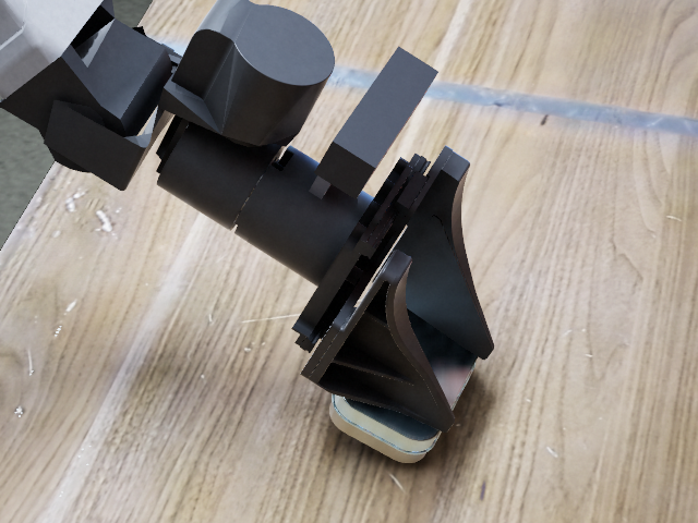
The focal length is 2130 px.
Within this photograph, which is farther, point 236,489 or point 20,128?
point 20,128

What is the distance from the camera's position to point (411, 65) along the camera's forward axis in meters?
1.108

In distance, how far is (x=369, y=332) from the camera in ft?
3.706

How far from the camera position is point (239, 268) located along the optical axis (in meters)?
1.302

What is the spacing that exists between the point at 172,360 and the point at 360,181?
231mm

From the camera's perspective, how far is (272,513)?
3.751 feet

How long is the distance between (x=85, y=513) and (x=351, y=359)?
166 mm

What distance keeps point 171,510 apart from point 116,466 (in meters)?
0.047

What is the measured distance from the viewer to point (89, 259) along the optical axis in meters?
1.311

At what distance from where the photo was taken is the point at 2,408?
120.9 cm

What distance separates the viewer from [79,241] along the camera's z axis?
1325 millimetres

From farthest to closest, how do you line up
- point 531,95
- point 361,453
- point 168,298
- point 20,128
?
point 20,128 → point 531,95 → point 168,298 → point 361,453

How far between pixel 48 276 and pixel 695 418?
39.9cm

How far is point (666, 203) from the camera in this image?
1347 mm

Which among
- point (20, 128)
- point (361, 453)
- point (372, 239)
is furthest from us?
point (20, 128)

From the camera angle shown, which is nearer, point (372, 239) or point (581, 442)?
point (372, 239)

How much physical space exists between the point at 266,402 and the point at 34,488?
0.141 meters

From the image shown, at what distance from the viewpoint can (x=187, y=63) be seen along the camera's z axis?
109.2 centimetres

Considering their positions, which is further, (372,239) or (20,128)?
(20,128)

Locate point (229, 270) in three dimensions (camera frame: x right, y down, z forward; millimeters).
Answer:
(-73, 6, 1301)

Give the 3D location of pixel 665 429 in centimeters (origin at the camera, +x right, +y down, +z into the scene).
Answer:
(17.7, 9.4, 118.9)

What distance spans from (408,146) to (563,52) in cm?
15.3

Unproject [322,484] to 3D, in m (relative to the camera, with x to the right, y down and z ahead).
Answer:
(-0.015, 0.121, 1.160)
